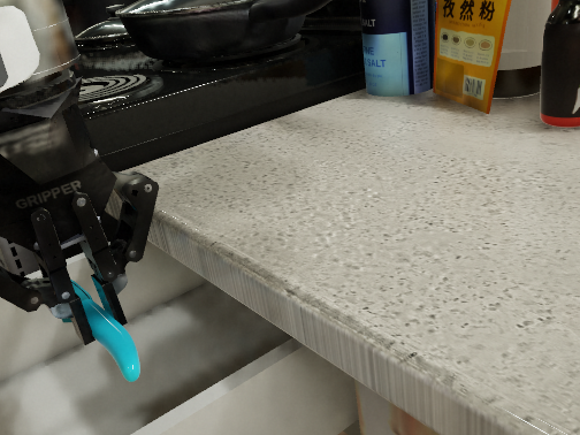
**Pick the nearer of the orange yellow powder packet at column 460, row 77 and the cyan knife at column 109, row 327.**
cyan knife

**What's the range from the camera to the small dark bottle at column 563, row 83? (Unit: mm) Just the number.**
479

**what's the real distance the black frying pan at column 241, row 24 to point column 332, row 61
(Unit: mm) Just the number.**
118

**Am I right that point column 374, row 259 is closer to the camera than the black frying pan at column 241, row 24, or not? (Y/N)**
Y.

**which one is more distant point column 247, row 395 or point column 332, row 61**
point column 332, row 61

